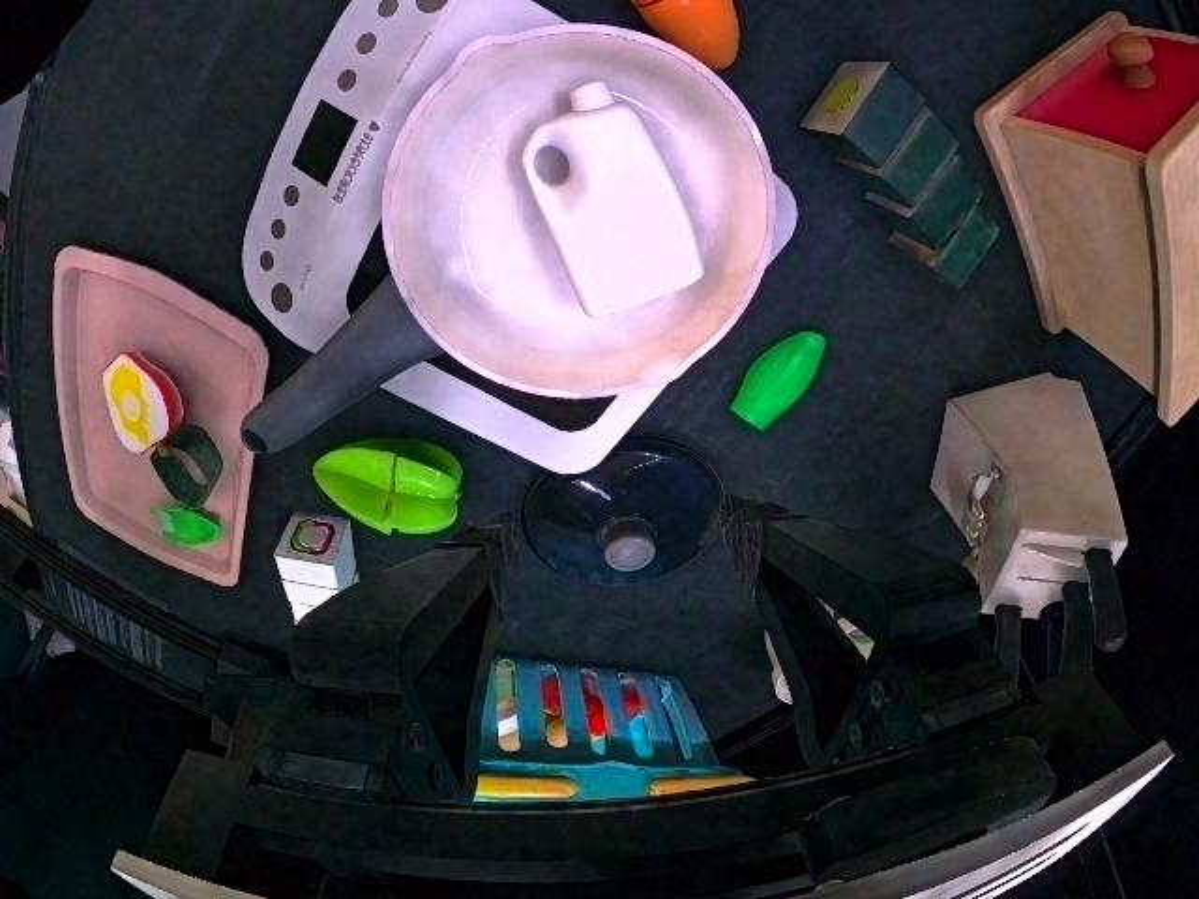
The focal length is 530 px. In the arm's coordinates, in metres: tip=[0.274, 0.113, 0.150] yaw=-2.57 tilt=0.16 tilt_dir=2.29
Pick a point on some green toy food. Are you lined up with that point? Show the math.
Green toy food: pixel (416, 478)
Spot straight below the gripper: (599, 378)
Error right in the image: about -0.085 m
Error up in the image: about -0.045 m
Image right, in the arm's axes = (cos(yaw), sin(yaw)) = (cos(-2.57), sin(-2.57)) = (-0.841, -0.541)
Image up, in the arm's axes = (-sin(yaw), cos(yaw)) = (0.541, -0.841)
Move = error right * image right + error up * image up = -0.085 * (-0.841, -0.541) + (-0.045) * (0.541, -0.841) = (0.047, 0.084) m
Goal = tip + move = (0.274, 0.113) + (0.047, 0.084) = (0.321, 0.197) m
Distance to move = sqrt(0.047^2 + 0.084^2) = 0.096 m
Lined up (within 0.02 m)? 0.096 >= 0.02, so no
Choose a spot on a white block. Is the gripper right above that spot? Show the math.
White block: pixel (315, 551)
Spot straight below the gripper: (599, 378)
Error right in the image: about -0.161 m
Error up in the image: about -0.097 m
Image right, in the arm's axes = (cos(yaw), sin(yaw)) = (cos(-2.57), sin(-2.57)) = (-0.841, -0.541)
Image up, in the arm's axes = (-sin(yaw), cos(yaw)) = (0.541, -0.841)
Move = error right * image right + error up * image up = -0.161 * (-0.841, -0.541) + (-0.097) * (0.541, -0.841) = (0.083, 0.169) m
Goal = tip + move = (0.274, 0.113) + (0.083, 0.169) = (0.357, 0.282) m
Distance to move = sqrt(0.083^2 + 0.169^2) = 0.188 m
Lined up (within 0.02 m)? 0.188 >= 0.02, so no
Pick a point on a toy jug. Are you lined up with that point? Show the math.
Toy jug: pixel (622, 195)
Spot straight below the gripper: (599, 378)
Error right in the image: about 0.007 m
Error up in the image: about 0.077 m
Image right, in the arm's axes = (cos(yaw), sin(yaw)) = (cos(-2.57), sin(-2.57)) = (-0.841, -0.541)
Image up, in the arm's axes = (-sin(yaw), cos(yaw)) = (0.541, -0.841)
Move = error right * image right + error up * image up = 0.007 * (-0.841, -0.541) + 0.077 * (0.541, -0.841) = (0.036, -0.069) m
Goal = tip + move = (0.274, 0.113) + (0.036, -0.069) = (0.310, 0.044) m
Distance to move = sqrt(0.036^2 + (-0.069)^2) = 0.078 m
Lined up (within 0.02 m)? 0.078 >= 0.02, so no
